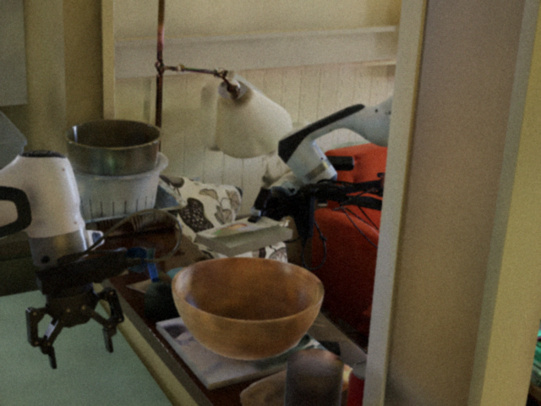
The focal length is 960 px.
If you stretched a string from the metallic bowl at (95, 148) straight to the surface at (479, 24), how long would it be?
Approximately 124 cm.
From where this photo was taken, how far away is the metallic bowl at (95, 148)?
Approximately 221 cm.
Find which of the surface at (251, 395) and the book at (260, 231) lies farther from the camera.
The book at (260, 231).
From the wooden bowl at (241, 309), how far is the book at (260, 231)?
Approximately 40 cm.
